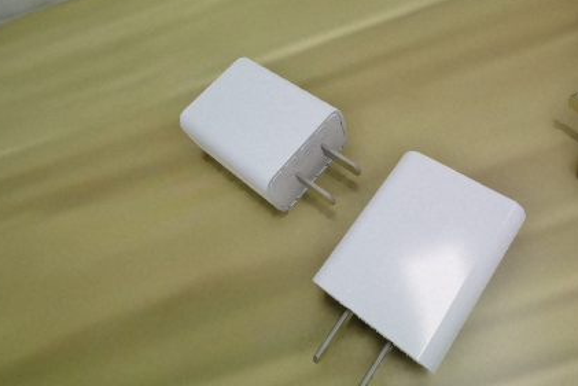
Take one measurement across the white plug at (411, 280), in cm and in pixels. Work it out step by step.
True span ≈ 3.5 cm
Edge pixels: (341, 239), (469, 314)
Apparent span = √((469 − 341)² + (314 − 239)²) = 148 px
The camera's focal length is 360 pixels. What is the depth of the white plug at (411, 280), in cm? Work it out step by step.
Depth = focal length × true span ÷ apparent span = 360 × 3.5 ÷ 148 = 8.5 cm
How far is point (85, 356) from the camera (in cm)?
11.5
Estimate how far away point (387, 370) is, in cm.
9.8
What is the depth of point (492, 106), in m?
0.127
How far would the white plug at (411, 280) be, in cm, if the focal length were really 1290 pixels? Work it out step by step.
Depth = focal length × true span ÷ apparent span = 1290 × 3.5 ÷ 148 = 30.5 cm
